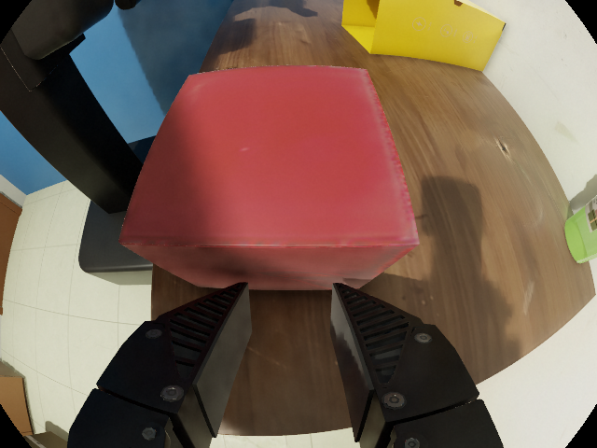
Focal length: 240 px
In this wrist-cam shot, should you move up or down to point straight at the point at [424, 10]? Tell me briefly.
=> Camera frame says up.
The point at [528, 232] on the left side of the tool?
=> No.
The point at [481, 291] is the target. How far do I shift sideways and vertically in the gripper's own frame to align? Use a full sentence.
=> It's 5.9 in right and 0.8 in down in the gripper's frame.
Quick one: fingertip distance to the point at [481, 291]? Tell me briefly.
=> That's about 6.1 in.
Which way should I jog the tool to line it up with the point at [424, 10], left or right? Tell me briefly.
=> Right, I think.
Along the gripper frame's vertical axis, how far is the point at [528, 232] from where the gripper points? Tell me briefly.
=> It's 0.9 in up.
